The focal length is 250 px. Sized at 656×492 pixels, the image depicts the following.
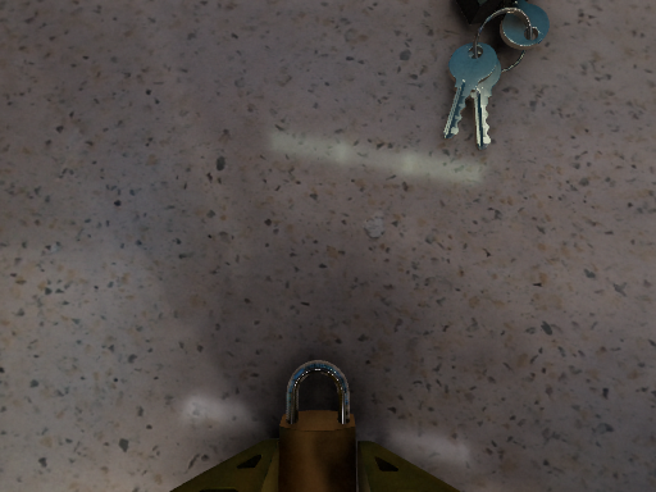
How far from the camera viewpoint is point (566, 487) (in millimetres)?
85

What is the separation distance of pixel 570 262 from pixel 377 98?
0.316ft

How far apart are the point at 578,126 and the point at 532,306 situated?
7.4cm

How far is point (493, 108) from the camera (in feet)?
0.319

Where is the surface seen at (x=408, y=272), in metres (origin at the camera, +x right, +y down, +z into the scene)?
(0.030, 0.010, 0.091)

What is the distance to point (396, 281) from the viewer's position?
9.1 centimetres

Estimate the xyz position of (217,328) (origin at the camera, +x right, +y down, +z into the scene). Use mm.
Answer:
(-40, 30, 89)

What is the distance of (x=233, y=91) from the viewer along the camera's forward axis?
0.097 m

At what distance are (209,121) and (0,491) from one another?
14.8cm

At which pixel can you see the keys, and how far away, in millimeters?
[473,74], 94 millimeters

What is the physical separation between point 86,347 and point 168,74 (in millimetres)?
107

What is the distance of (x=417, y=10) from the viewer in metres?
0.101

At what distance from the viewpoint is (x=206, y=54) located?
99 mm

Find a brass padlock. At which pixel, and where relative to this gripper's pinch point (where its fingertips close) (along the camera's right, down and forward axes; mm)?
[315,463], offset (0, -4, -9)

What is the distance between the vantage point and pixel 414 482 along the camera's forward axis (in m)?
0.061

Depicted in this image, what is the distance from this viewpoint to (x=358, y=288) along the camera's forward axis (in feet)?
0.297
